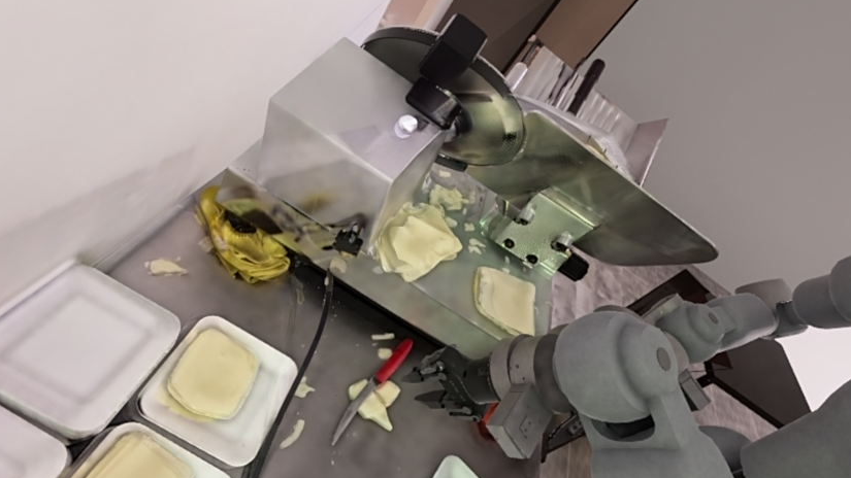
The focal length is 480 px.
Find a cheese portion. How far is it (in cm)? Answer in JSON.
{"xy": [227, 376], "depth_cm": 58.5}
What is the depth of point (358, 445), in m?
0.633
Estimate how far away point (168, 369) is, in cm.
56.1
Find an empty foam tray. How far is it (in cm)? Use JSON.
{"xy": [23, 355], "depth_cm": 48.9}
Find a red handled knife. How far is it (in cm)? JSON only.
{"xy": [375, 379], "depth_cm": 69.9}
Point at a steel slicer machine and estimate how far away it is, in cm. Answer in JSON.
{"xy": [400, 94], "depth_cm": 64.3}
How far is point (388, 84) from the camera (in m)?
0.641
